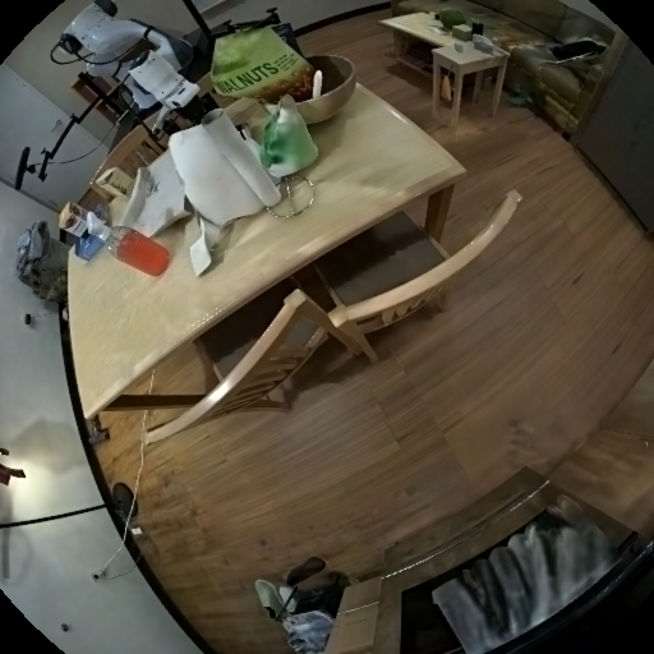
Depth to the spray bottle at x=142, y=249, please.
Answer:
0.577 m.
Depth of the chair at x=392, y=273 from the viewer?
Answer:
0.873 m.
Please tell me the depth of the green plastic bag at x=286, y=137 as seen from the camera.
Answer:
0.531 m.
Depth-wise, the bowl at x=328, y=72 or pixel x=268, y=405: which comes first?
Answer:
The bowl at x=328, y=72.
